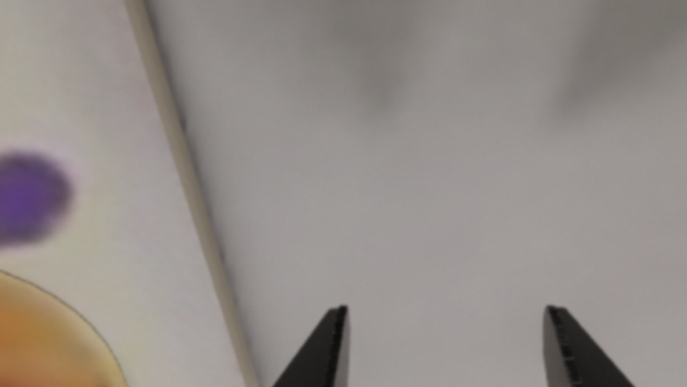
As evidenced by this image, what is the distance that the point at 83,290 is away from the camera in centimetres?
16.8

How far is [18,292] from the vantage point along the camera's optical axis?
0.554ft

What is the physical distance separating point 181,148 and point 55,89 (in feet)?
0.07

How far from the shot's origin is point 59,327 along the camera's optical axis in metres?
0.18

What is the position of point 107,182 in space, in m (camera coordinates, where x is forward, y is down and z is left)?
(0.149, -0.002, 0.035)

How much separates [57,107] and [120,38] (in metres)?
0.02

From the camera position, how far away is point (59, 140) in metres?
0.14

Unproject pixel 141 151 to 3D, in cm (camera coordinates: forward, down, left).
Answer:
(14.5, -0.6, 2.9)

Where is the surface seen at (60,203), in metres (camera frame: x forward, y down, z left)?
(0.153, 0.001, 0.043)

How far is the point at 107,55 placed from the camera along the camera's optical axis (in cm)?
13.2

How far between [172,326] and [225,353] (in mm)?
12

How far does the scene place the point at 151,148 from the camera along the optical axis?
0.473 ft

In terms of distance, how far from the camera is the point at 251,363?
0.19 meters

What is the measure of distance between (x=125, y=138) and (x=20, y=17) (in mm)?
23

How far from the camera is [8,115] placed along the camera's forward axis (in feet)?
0.46

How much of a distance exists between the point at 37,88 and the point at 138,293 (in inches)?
1.77

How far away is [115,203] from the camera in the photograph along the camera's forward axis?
6.01 inches
